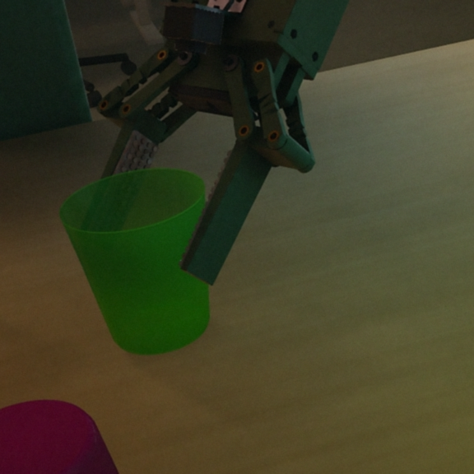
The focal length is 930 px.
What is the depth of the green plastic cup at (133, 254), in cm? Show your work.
Real size ≈ 10.4 cm
Endpoints: (130, 171), (138, 354)
Size in the image = √((138 − 130)² + (354 − 171)²) = 183 px
Distance = focal length × real size / size in the image = 930 × 10.4 / 183 = 52.9 cm
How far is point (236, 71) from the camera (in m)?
0.495
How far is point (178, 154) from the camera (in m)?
0.783
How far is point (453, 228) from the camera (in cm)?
59.9
